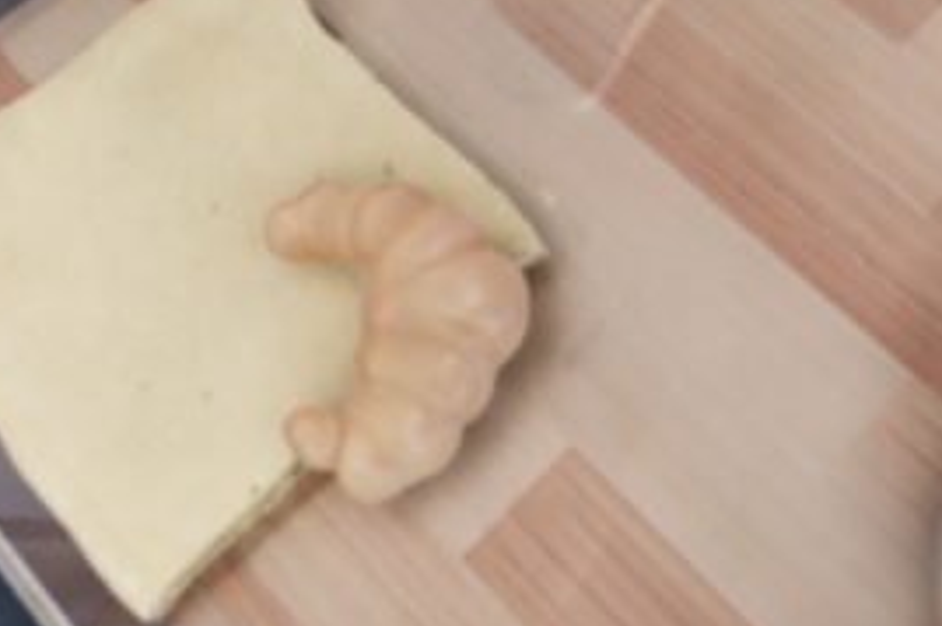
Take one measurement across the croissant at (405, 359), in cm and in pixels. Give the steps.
Real size ≈ 5.7 cm
Endpoints: (387, 182), (418, 482)
Apparent size = √((418 - 387)² + (482 - 182)²) = 302 px
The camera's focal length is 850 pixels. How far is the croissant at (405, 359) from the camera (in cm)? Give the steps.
Distance = focal length × real size / apparent size = 850 × 5.7 / 302 = 16.0 cm
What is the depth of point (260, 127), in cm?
18.8
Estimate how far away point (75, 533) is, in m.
0.158
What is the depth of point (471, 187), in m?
0.178
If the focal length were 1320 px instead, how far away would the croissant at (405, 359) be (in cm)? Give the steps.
Distance = focal length × real size / apparent size = 1320 × 5.7 / 302 = 24.9 cm
